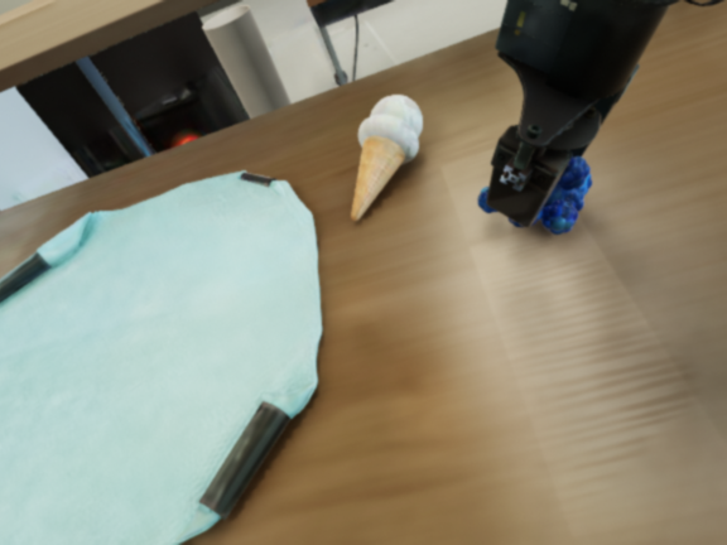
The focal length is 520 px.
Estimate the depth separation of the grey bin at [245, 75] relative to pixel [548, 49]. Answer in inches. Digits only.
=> 50.5
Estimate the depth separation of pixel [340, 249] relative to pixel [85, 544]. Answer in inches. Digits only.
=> 3.8
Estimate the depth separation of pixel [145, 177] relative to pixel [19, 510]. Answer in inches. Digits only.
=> 9.6
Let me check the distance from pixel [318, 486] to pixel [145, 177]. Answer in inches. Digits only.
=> 15.3
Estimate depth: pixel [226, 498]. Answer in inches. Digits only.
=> 8.6
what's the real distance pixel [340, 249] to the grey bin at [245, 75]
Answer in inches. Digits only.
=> 52.0
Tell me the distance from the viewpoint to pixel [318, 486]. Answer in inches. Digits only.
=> 8.6
